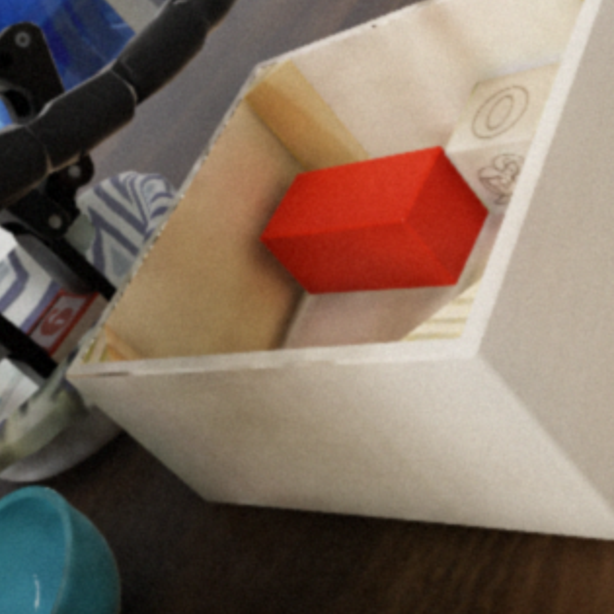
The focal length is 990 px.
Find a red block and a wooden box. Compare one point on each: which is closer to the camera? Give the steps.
Red block: pixel (404, 244), depth ≈ 27.5 cm
Wooden box: pixel (455, 435), depth ≈ 19.5 cm
Compare the depths: 19.5 < 27.5
Answer: wooden box
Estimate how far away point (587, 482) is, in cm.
18.8
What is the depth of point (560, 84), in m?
0.211
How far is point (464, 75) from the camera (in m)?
0.295
